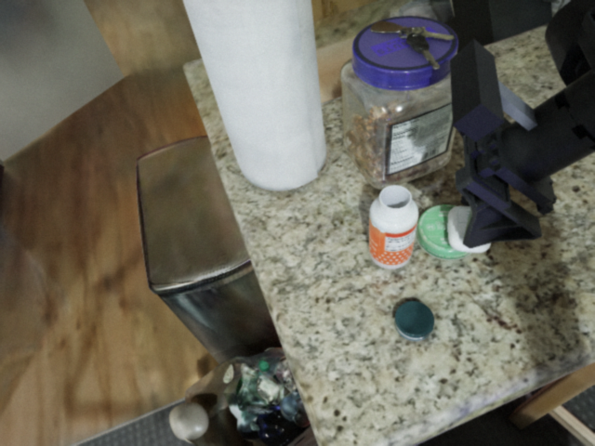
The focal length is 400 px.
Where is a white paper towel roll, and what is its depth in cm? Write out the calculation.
Pixel: (256, 96)
Edges: (214, 97), (319, 86)
Size in the image = √((319 − 214)² + (97 − 86)²) = 106 px
Actual size ≈ 12.8 cm
Distance from the camera = focal length × actual size / size in the image = 400 × 12.8 / 106 = 48.3 cm
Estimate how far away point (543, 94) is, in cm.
61.8
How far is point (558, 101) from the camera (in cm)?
32.5
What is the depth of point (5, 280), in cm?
177.2
